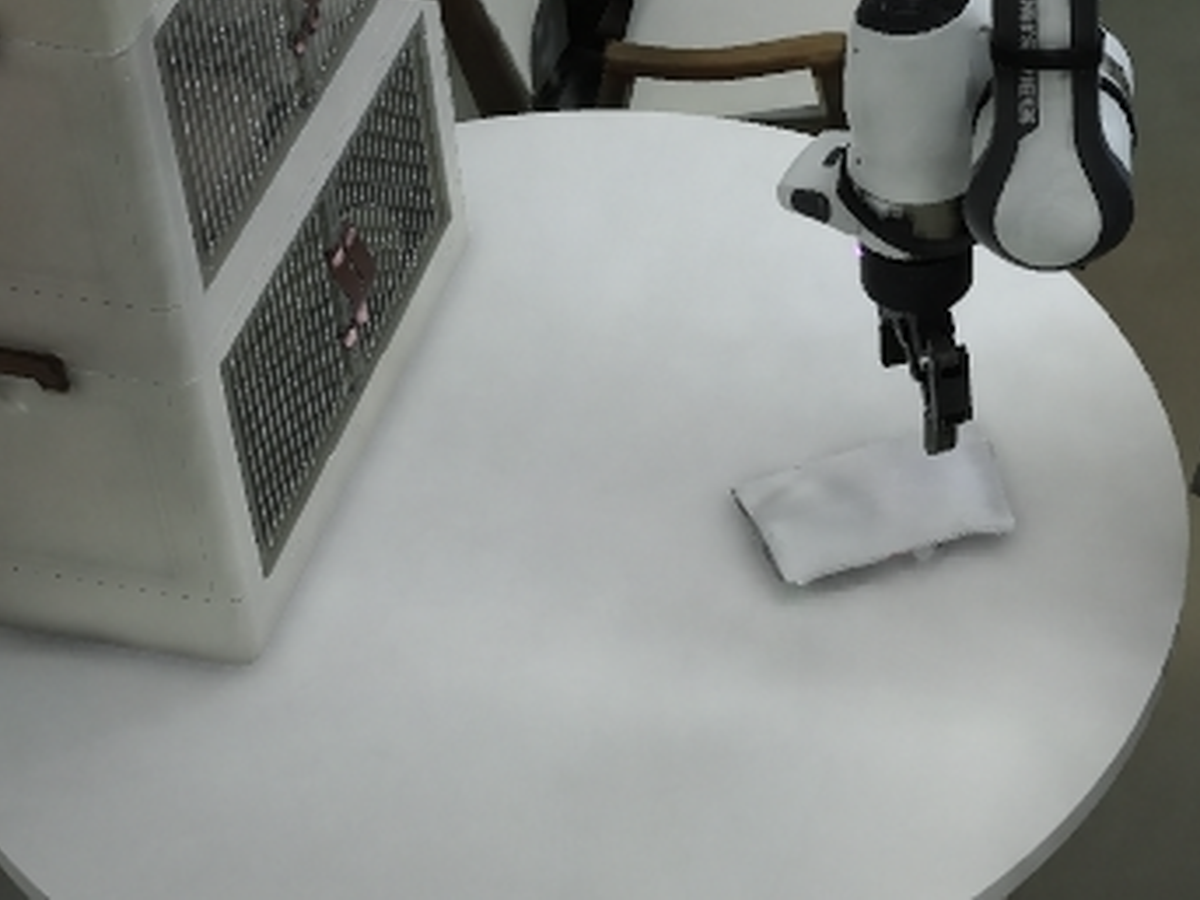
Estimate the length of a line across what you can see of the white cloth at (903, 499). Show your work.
True size ≈ 18.4 cm
Endpoints: (759, 542), (997, 472)
Size in the image = √((997 − 759)² + (542 − 472)²) = 248 px
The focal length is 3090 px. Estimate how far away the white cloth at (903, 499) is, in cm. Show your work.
Distance = focal length × true size / size in the image = 3090 × 18.4 / 248 = 229.3 cm
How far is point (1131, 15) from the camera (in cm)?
393.9
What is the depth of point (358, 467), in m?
2.281
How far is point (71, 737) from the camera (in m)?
2.087
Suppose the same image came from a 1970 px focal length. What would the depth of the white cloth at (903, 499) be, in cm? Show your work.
Distance = focal length × true size / size in the image = 1970 × 18.4 / 248 = 146.2 cm
